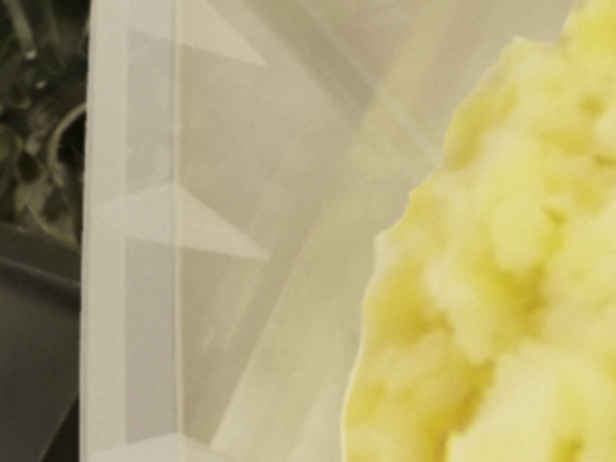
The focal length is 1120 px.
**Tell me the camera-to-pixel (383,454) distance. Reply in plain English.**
Roughly 233 millimetres from the viewpoint.

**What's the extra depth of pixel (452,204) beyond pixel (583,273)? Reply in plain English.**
Pixel (452,204) sits 42 millimetres further back.

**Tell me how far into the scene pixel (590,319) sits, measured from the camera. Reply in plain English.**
Around 217 millimetres.

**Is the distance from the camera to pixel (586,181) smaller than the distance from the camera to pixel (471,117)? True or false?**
true

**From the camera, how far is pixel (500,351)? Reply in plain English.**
Roughly 238 millimetres.

